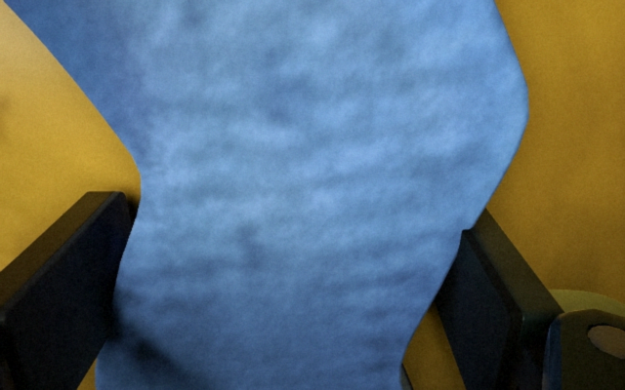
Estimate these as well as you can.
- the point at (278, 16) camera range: 6.1 centimeters
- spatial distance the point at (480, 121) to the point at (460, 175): 0.9 centimeters
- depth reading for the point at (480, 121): 6.7 centimeters
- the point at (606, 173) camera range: 9.1 centimeters
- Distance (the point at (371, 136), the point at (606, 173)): 5.5 centimeters
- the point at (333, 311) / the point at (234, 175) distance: 3.0 centimeters
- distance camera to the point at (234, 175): 7.0 centimeters
